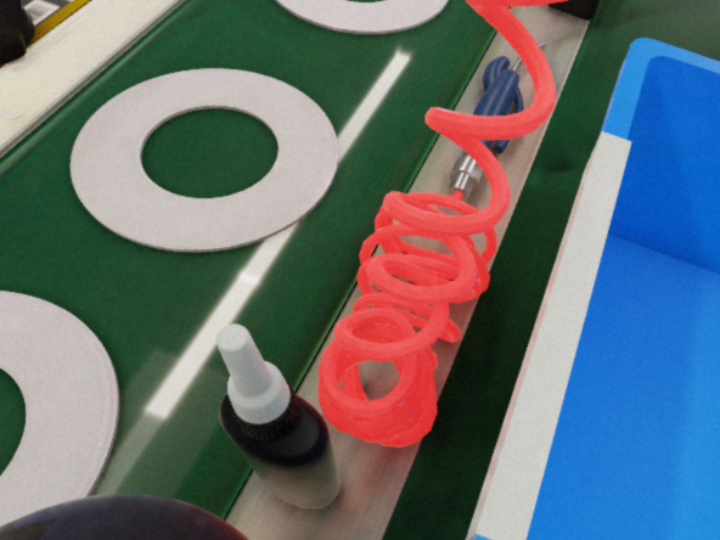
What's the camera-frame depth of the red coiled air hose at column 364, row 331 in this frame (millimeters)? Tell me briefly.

The depth is 279 millimeters.

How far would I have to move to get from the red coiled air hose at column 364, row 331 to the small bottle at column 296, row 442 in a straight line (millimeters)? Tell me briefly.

66 millimeters

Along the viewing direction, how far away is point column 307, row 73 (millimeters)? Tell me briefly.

About 543 millimeters.

